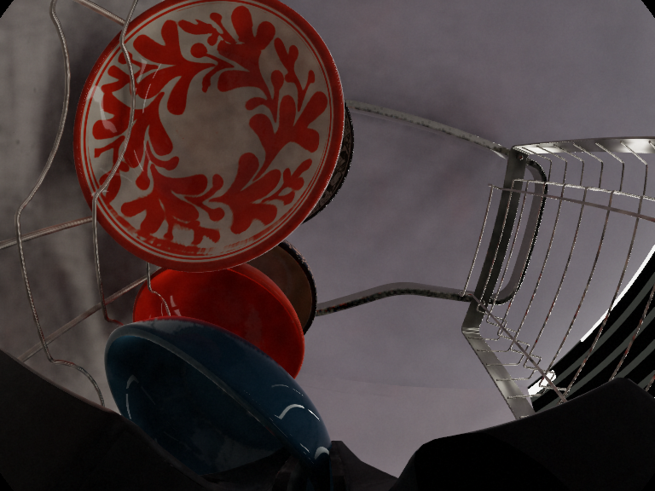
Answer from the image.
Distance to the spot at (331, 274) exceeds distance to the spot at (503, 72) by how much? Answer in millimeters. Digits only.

229

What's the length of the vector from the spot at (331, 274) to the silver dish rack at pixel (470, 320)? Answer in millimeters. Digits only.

248

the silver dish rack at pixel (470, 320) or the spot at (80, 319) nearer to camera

spot at (80, 319)

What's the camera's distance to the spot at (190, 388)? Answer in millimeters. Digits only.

126

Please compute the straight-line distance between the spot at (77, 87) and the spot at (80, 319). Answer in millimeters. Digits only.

120

